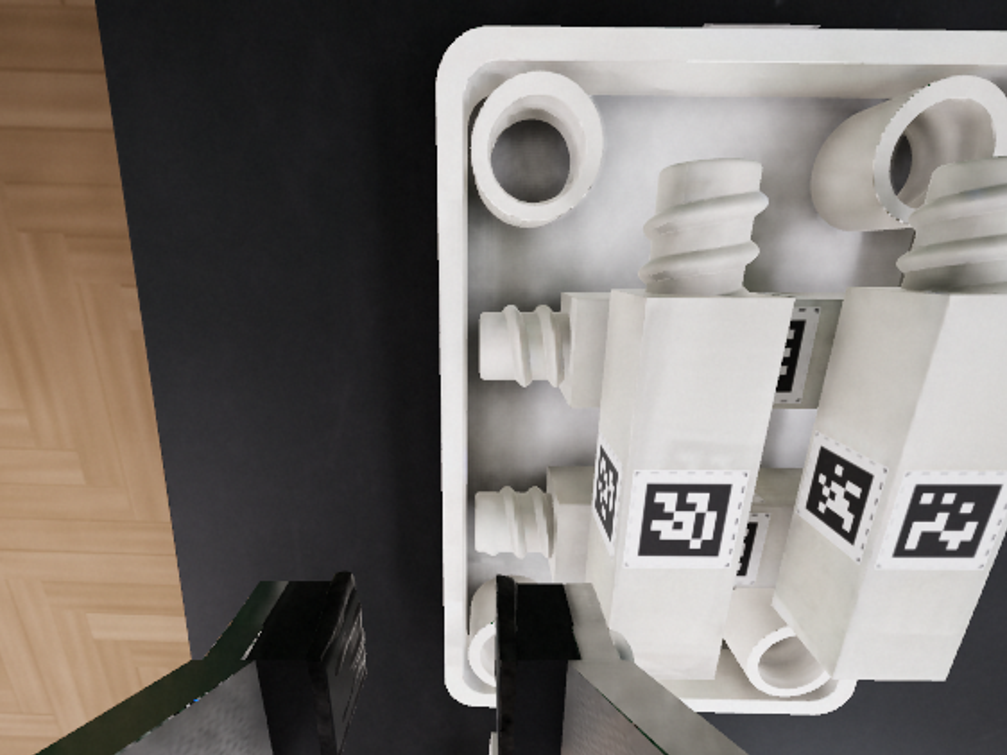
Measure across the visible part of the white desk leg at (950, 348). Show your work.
Real span ≈ 12.4 cm
Edge pixels: (872, 679), (996, 156)
Apparent span = √((996 - 872)² + (679 - 156)²) = 537 px
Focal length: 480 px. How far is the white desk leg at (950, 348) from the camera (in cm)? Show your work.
Distance from the camera = focal length × real span / apparent span = 480 × 12.4 / 537 = 11.1 cm
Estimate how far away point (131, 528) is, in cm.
104.1
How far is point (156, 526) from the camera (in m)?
1.038
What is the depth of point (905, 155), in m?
0.140
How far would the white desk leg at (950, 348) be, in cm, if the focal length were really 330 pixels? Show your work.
Distance from the camera = focal length × real span / apparent span = 330 × 12.4 / 537 = 7.6 cm
